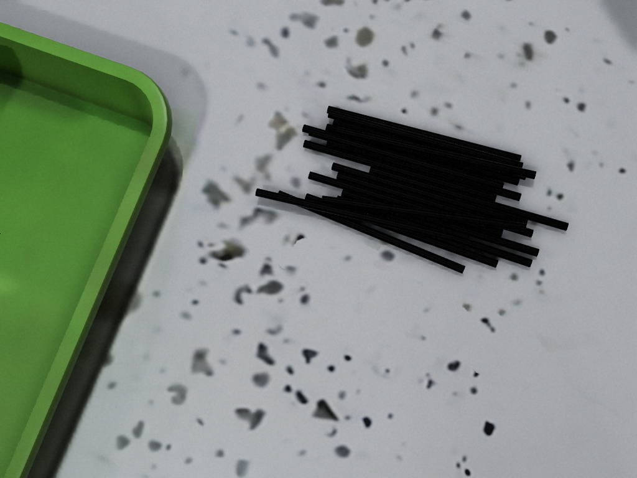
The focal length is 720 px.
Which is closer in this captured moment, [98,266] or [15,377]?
[98,266]

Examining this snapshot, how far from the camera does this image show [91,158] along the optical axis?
45.3cm

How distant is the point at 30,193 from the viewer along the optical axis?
453 millimetres

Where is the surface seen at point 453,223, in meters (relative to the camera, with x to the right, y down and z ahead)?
(0.079, -0.009, 0.423)

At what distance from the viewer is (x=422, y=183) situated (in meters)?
0.428

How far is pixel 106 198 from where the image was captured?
448 mm

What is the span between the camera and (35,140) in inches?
18.06

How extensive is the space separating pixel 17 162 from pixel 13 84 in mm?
52

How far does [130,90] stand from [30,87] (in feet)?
0.284

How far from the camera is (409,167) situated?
43.1 cm

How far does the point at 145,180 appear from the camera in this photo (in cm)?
40.4

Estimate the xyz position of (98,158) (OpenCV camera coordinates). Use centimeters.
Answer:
(-13.8, -5.0, 45.3)

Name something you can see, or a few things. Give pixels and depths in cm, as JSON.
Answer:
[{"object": "black straw", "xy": [356, 214], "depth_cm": 42.5}]

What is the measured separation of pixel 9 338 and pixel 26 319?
0.60 inches

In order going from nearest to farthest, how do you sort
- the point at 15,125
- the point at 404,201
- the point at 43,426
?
the point at 43,426 < the point at 404,201 < the point at 15,125

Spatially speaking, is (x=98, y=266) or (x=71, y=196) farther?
(x=71, y=196)

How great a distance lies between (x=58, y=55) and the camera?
1.384 ft

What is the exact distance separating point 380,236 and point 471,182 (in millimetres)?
62
